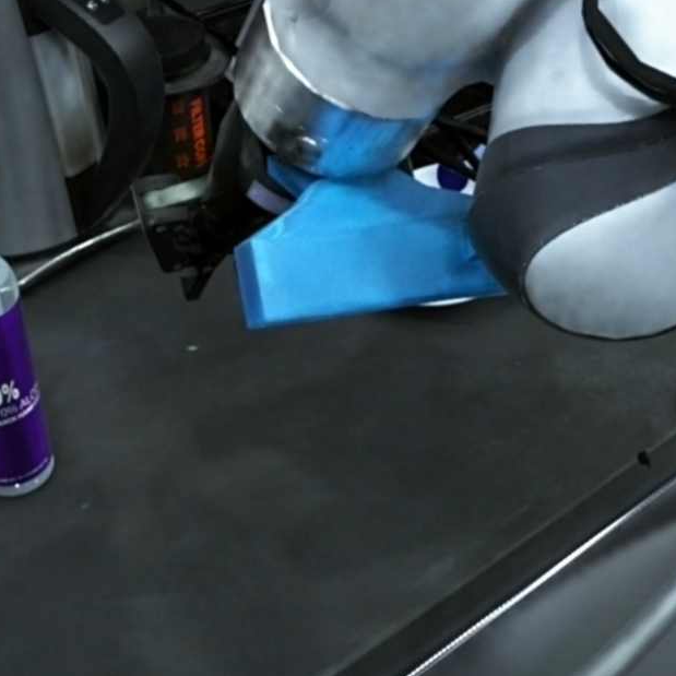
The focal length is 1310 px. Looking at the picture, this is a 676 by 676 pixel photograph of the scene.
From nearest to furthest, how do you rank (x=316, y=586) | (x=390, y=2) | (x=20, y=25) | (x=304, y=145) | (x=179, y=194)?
(x=390, y=2) → (x=304, y=145) → (x=179, y=194) → (x=316, y=586) → (x=20, y=25)

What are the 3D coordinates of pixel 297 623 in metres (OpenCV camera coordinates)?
(-0.022, 0.151, 0.700)

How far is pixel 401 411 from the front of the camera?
828 mm

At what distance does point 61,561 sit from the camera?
73.5 centimetres

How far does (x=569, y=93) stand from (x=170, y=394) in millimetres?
458

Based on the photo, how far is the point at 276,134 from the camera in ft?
1.781

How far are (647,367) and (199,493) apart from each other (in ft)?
0.990

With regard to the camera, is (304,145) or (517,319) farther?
(517,319)

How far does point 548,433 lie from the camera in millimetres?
811

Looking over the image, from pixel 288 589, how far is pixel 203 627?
51 millimetres

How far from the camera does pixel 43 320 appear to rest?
90.8 cm

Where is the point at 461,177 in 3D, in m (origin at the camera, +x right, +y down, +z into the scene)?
(0.090, -0.118, 0.963)

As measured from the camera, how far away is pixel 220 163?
1.973 feet

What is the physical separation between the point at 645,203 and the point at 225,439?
43.9cm

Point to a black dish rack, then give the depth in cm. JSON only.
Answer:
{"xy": [232, 13], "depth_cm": 118.4}

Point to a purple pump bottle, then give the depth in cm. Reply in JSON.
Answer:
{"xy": [3, 428], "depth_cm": 73.9}

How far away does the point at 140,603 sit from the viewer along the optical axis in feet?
2.334

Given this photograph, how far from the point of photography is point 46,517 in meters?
0.762

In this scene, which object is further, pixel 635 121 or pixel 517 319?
pixel 517 319
